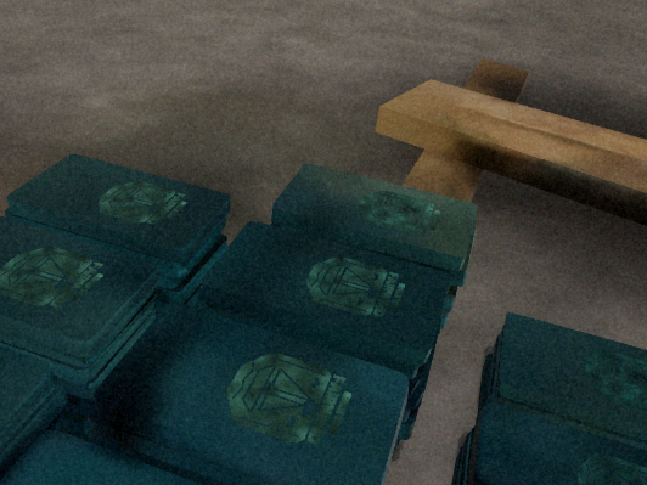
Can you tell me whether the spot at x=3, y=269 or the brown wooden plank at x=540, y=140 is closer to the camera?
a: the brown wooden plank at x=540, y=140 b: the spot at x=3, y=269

b

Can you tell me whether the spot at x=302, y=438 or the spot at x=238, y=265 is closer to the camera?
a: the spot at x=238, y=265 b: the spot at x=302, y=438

b

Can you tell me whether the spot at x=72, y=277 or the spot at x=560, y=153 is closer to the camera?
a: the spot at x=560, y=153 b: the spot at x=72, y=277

b

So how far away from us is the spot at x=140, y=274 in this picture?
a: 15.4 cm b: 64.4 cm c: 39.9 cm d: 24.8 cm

d

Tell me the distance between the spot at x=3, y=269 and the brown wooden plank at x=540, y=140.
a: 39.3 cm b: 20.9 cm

a

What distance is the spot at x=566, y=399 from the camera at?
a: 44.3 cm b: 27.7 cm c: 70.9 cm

b

